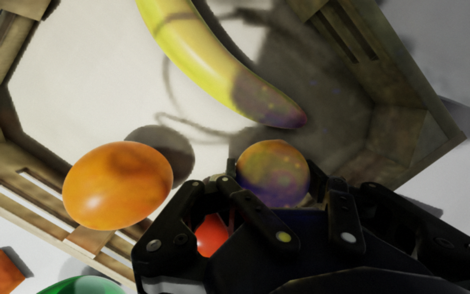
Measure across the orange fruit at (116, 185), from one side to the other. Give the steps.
True span: about 6.4 cm
Opposite edges: (97, 147), (135, 223)
Apparent span = sqrt((135 - 97)^2 + (223 - 147)^2) = 85 px
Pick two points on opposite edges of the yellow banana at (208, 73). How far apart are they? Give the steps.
True span: about 3.3 cm
Opposite edges: (197, 85), (229, 52)
Apparent span = sqrt((229 - 197)^2 + (85 - 52)^2) = 46 px
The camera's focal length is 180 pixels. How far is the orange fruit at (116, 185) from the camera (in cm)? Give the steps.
Depth = focal length * true span / apparent span = 180 * 6.4 / 85 = 13.6 cm
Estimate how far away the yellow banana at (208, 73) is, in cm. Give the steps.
Depth = focal length * true span / apparent span = 180 * 3.3 / 46 = 12.9 cm
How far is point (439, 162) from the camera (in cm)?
19.1
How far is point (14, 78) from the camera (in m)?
0.161
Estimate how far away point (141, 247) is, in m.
0.069
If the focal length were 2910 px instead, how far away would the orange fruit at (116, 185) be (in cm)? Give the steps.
Depth = focal length * true span / apparent span = 2910 * 6.4 / 85 = 219.1 cm
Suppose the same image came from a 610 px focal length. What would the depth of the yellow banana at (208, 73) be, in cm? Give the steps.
Depth = focal length * true span / apparent span = 610 * 3.3 / 46 = 43.8 cm
